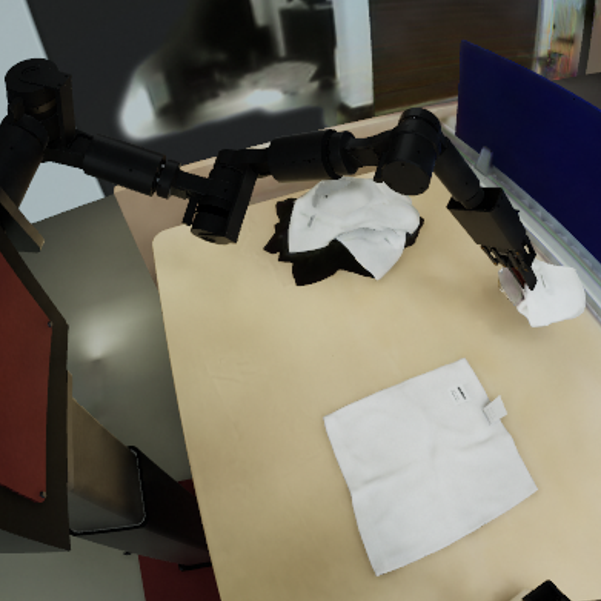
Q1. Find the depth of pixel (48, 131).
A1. 0.495m

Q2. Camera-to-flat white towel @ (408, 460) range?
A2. 0.653m

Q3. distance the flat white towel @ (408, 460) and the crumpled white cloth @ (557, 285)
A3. 0.410m

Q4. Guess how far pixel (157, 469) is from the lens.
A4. 0.729m

